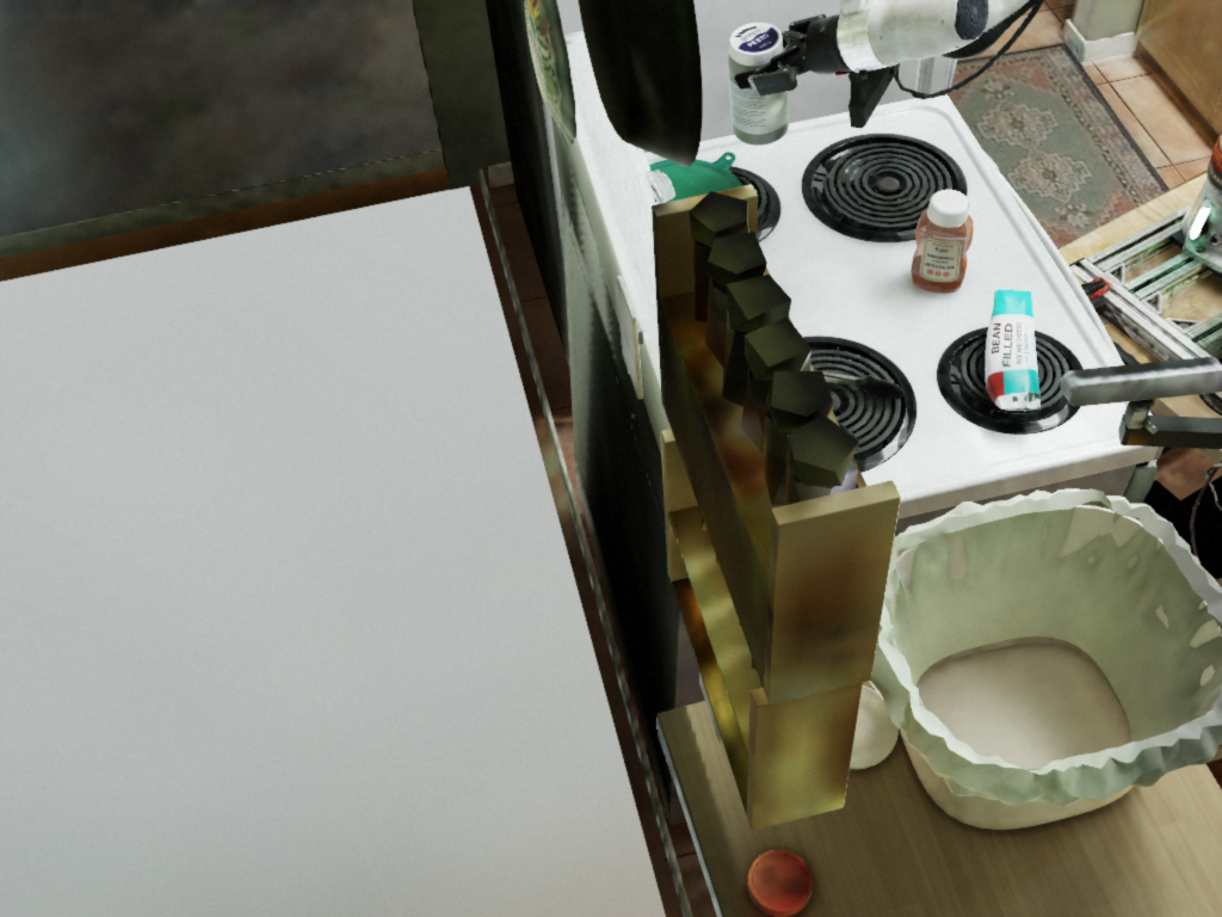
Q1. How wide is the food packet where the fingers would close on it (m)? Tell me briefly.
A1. Best guess: 0.06 m.

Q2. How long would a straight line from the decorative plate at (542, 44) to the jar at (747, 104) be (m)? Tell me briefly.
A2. Approximately 0.52 m.

